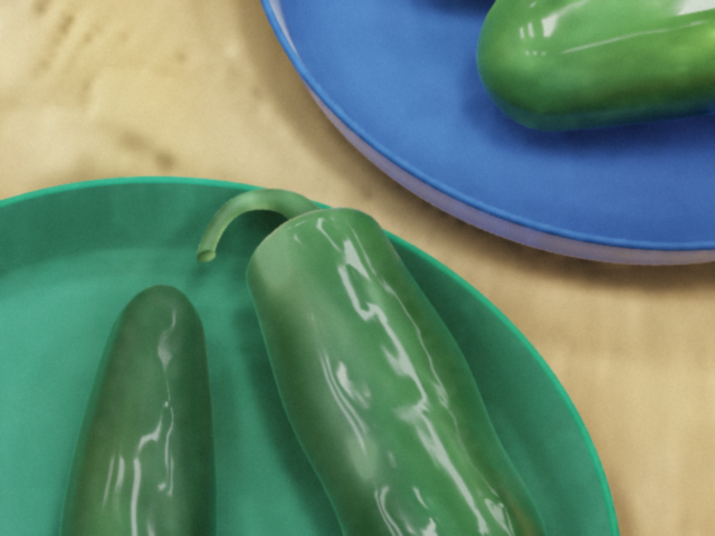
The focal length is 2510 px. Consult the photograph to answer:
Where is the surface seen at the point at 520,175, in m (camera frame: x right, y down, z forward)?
(0.039, -0.022, 0.596)

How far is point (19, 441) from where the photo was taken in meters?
0.537

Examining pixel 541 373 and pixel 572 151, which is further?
pixel 572 151

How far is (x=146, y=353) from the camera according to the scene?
20.46 inches

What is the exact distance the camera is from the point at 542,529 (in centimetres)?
51.1

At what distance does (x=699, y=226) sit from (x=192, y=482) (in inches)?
6.03

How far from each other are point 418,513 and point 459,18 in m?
0.166

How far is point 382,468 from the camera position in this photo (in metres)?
0.508

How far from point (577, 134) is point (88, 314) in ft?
0.424

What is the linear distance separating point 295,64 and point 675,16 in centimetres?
8.8

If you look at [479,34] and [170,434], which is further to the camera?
[479,34]

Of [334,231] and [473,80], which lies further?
[473,80]

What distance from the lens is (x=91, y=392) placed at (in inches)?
20.55

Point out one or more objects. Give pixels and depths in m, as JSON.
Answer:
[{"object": "dark green pepper", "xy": [327, 325], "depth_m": 0.523}, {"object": "small pepper", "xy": [149, 481], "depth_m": 0.499}]

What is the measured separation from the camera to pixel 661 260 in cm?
57.8

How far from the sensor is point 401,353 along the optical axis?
52.1 centimetres

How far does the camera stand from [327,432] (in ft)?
1.696

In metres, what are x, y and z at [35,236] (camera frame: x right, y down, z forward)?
(-0.072, -0.007, 0.557)
